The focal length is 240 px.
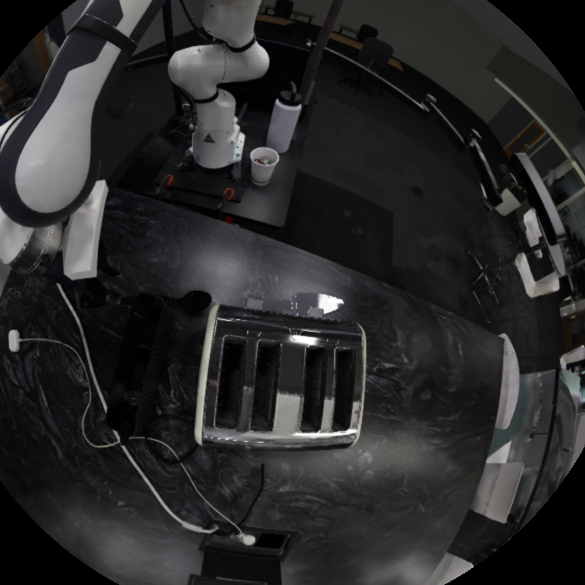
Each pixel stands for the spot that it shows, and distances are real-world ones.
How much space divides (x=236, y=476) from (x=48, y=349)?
0.541 meters

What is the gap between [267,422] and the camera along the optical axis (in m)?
0.354

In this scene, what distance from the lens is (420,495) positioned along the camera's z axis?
48.2 cm

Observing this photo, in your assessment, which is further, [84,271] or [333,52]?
[333,52]

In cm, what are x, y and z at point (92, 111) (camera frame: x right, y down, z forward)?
(-14.8, -13.3, 9.4)

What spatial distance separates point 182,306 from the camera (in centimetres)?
47.3

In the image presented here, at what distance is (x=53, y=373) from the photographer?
34.0 cm

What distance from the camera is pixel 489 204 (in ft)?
1.174

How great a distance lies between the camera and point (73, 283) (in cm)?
23.4

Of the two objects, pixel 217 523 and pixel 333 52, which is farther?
pixel 333 52

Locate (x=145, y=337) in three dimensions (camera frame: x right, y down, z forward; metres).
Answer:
(-0.309, 0.099, 0.431)

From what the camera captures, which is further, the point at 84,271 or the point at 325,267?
the point at 325,267

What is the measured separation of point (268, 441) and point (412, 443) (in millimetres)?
487

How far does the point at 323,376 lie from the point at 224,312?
18.2cm

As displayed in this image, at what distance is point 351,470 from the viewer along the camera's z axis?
46.9 cm

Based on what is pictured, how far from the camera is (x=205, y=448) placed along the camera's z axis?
1.345ft

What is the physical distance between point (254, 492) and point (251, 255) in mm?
563
